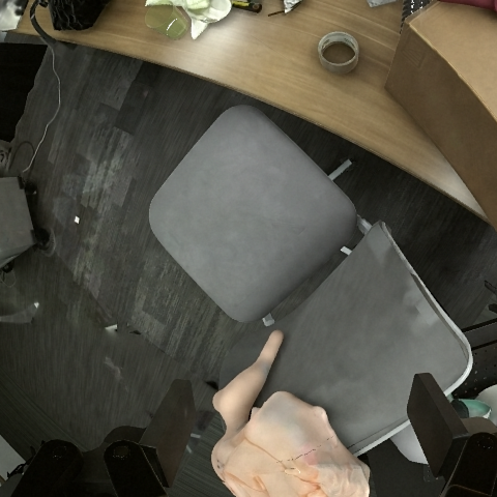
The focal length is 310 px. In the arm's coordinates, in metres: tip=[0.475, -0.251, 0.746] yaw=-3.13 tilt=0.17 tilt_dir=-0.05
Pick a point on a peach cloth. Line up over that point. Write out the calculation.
Peach cloth: pixel (307, 459)
Where the gripper would land: (335, 216)
Offset right in the image ≈ -0.010 m
Offset up in the image ≈ -0.242 m
Image right, in the arm's axes = (cos(yaw), sin(yaw)) = (cos(-3.13), sin(-3.13)) = (-1.000, -0.012)
Image up, in the arm's axes = (-sin(yaw), cos(yaw)) = (0.012, -1.000)
Move = offset right * image right + offset up * image up = -0.010 * (-1.000, -0.012) + (-0.242) * (0.012, -1.000) = (0.007, 0.242) m
New position = tip + move = (0.475, -0.251) + (0.007, 0.242) = (0.482, -0.009) m
Distance to move = sqrt(0.007^2 + 0.242^2) = 0.242 m
Lined up to begin with (within 0.02 m)? 0.242 >= 0.02, so no
